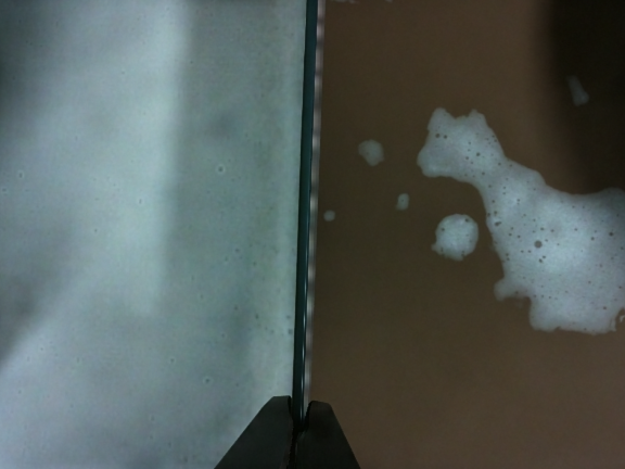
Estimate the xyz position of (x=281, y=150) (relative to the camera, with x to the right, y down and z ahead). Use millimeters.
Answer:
(-6, -17, 129)

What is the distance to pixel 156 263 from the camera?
133mm

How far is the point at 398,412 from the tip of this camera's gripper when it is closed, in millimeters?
83

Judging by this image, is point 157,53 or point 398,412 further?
point 398,412

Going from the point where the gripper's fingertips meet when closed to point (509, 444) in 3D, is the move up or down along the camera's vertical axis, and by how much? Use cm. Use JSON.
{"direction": "down", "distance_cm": 2.6}

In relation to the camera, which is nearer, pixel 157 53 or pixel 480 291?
pixel 157 53

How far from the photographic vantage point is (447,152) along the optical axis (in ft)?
0.581

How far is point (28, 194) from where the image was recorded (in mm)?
140

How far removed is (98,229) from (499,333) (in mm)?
107

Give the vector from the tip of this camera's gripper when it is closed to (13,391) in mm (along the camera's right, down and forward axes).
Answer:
(-61, 2, 34)

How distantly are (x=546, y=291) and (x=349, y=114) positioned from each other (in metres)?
0.073

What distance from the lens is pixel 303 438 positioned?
0.083 m

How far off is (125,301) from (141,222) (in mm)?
17

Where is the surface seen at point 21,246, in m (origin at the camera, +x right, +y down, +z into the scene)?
(-0.062, 0.003, 0.139)

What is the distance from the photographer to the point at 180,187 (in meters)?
0.134

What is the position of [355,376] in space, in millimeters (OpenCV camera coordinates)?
(12, 40, 182)

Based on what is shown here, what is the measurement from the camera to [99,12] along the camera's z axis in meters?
0.138

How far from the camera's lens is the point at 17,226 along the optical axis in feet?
0.458

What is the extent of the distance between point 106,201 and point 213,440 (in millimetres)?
54

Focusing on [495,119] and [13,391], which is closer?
[13,391]

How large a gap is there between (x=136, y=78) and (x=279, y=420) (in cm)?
8.2

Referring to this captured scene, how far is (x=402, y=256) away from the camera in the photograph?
180 mm

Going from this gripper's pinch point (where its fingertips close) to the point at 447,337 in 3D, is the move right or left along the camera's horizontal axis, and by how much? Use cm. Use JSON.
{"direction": "right", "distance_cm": 3.9}

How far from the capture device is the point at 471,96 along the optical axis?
0.178 m
